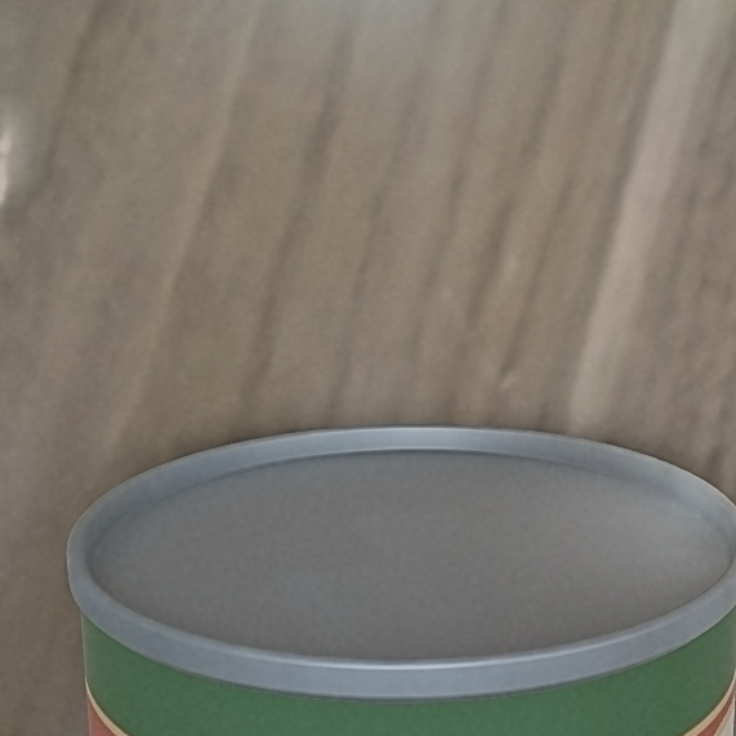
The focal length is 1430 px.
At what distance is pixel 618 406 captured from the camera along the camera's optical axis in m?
0.174

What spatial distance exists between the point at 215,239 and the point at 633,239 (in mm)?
50

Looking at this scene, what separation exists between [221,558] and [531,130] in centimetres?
6.3

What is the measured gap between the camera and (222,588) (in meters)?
0.134

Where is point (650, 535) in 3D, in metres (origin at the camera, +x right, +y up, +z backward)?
(0.029, -0.017, -0.145)

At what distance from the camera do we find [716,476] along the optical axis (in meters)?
0.175

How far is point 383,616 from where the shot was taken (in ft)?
0.417

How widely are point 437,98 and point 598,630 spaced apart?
71 millimetres

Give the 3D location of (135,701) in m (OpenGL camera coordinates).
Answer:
(-0.020, -0.029, -0.125)

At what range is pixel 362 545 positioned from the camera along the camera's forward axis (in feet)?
0.473

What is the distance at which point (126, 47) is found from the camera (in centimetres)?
16.8

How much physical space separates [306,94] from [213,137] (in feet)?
0.040

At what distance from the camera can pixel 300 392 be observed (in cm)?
17.7

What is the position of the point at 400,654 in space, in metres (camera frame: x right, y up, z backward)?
(0.003, -0.024, -0.120)

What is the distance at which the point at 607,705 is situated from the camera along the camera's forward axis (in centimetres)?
11.7

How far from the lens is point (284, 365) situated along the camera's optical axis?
0.176 metres

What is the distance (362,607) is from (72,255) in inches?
2.65
